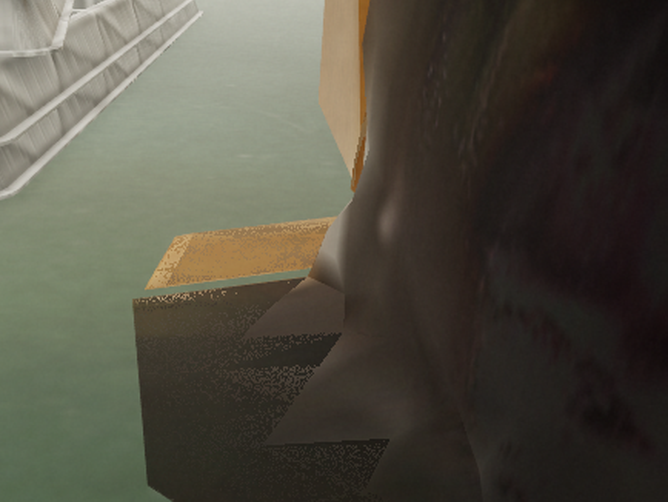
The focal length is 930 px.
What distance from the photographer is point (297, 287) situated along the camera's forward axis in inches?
7.28

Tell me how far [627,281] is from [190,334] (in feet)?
0.29

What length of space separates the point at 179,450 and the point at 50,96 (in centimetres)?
17.2

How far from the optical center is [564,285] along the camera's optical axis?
0.10 metres

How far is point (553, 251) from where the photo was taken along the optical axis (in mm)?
103

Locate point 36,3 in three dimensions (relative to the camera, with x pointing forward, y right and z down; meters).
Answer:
(0.256, -0.084, -0.070)

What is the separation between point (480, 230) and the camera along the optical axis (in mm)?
120

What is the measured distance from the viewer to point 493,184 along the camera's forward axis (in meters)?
0.12

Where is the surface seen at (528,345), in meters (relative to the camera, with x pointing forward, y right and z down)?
(0.109, 0.022, 0.011)

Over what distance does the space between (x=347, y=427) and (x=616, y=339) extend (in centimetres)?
5.3

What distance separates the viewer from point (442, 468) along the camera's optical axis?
123mm

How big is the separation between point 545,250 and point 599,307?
0.038ft

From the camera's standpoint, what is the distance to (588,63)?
0.315 ft

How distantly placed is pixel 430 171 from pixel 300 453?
0.143 ft

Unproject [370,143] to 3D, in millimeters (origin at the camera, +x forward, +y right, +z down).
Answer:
(159, 6, -18)

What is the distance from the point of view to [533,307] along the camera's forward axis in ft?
0.35

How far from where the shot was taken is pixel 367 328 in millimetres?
160
